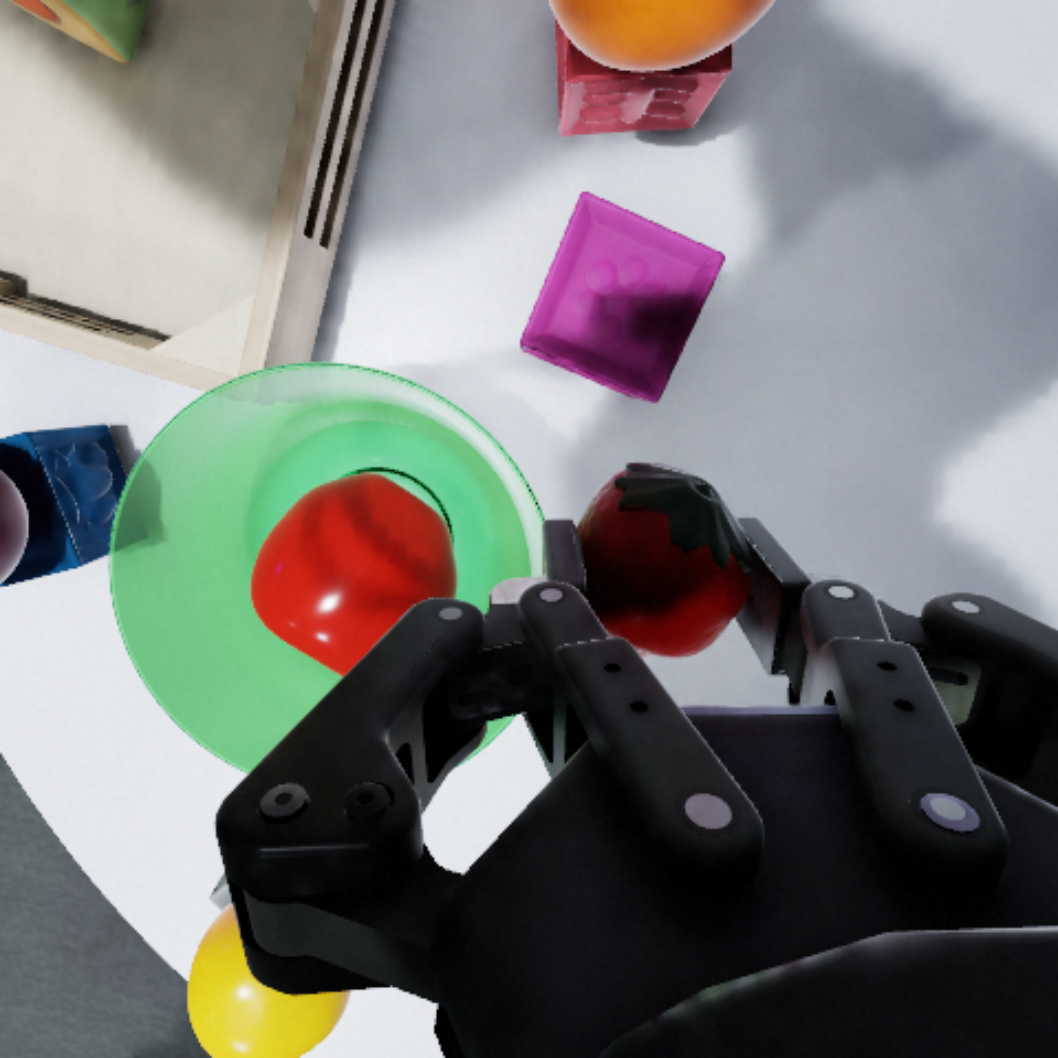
[request] How wide does the magenta cube near (633, 316) measure?
A: 1.2 in
B: 2.1 in
[reply] B
